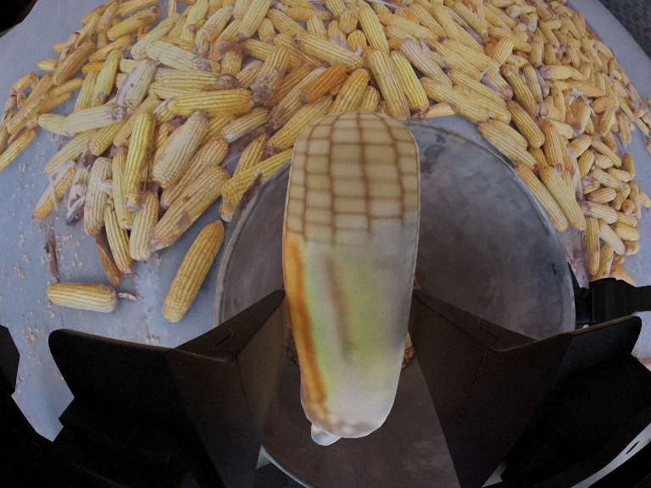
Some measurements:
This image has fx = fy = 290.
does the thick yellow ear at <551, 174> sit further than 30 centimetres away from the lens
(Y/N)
Y
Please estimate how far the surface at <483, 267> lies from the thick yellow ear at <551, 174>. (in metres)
0.482 metres
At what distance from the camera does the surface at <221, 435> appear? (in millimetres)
46 millimetres
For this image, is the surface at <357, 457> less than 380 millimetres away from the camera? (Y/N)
Y
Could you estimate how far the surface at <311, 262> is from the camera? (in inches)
3.3 inches
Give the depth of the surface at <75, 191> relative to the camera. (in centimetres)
47.1 centimetres
